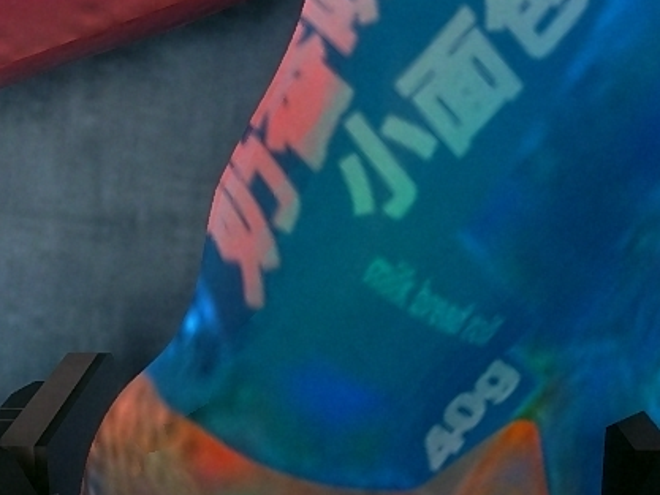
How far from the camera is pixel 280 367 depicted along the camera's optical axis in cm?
9.3

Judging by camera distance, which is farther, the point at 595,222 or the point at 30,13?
the point at 30,13

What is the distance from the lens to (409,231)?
0.09 metres

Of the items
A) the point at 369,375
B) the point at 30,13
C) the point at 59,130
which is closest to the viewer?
the point at 369,375

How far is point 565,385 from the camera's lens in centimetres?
11.2

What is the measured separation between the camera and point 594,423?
118mm

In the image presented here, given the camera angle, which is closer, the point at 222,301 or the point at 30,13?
the point at 222,301

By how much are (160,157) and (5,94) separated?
3.0 centimetres

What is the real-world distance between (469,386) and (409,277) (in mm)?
16

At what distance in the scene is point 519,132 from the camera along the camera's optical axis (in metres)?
0.09

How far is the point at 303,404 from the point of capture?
9.3 centimetres

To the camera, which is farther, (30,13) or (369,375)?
(30,13)

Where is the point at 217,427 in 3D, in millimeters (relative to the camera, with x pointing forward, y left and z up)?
(93, 12, -18)

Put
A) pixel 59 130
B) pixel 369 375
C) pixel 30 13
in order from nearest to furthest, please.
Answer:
pixel 369 375 → pixel 30 13 → pixel 59 130

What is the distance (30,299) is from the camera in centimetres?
16.7

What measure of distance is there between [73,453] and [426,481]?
52 mm

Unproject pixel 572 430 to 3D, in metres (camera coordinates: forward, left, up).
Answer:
(0.116, -0.030, -0.023)

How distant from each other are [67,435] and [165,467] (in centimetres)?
3.1

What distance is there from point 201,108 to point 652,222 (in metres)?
0.09

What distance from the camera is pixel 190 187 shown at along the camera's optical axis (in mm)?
164

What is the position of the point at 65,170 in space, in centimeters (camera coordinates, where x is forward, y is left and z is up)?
(16.4, 4.8, 1.4)

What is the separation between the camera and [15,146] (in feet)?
0.54

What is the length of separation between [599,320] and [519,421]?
0.050 ft
